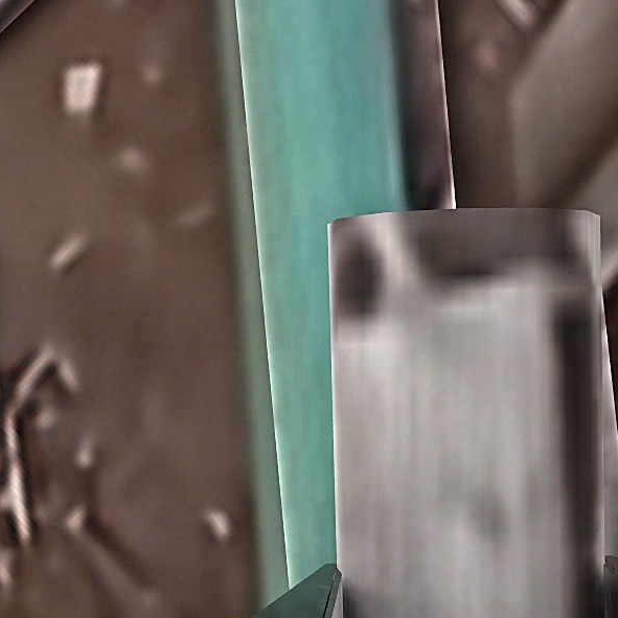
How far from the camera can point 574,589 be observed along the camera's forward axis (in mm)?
111

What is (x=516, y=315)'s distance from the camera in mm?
109

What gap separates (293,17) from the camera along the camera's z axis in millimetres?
181

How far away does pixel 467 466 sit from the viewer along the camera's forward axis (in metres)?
0.108

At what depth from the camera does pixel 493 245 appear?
108mm

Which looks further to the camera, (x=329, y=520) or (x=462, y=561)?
(x=329, y=520)

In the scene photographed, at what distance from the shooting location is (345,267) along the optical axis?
116 mm

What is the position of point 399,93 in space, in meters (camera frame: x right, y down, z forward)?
(0.013, -0.031, 0.180)

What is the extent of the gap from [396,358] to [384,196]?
7.1 cm

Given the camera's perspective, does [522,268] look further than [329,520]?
No

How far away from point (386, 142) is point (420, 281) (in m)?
0.073

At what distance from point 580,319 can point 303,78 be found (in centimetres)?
8.0

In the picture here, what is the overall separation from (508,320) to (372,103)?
0.077 meters

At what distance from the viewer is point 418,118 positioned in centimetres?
18.2

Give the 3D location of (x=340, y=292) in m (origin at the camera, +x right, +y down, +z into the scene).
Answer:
(0.003, -0.002, 0.116)

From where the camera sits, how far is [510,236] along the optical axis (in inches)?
4.28

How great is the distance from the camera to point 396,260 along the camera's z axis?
11.0 cm

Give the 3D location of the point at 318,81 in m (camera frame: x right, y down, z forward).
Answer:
(0.001, -0.033, 0.180)

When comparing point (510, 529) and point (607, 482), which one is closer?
point (510, 529)

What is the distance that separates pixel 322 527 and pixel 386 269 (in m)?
0.077
